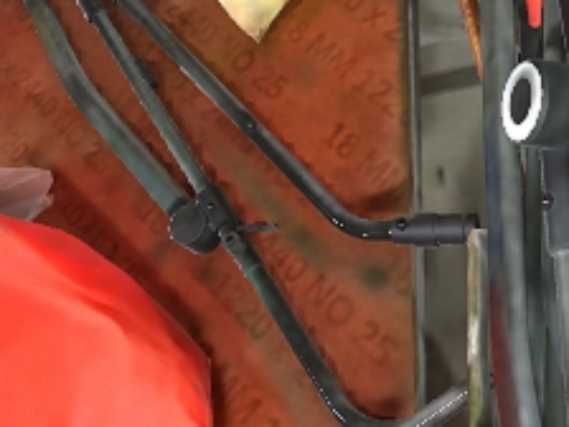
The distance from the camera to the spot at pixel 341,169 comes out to 105 cm.
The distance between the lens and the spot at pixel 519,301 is 71 cm.
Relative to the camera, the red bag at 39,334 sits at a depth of 101 cm.
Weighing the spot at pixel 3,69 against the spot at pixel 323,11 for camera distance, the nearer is the spot at pixel 323,11.
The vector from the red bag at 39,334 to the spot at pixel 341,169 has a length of 32 cm.
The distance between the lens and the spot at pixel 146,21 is 118 cm.
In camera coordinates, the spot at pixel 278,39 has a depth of 114 cm.
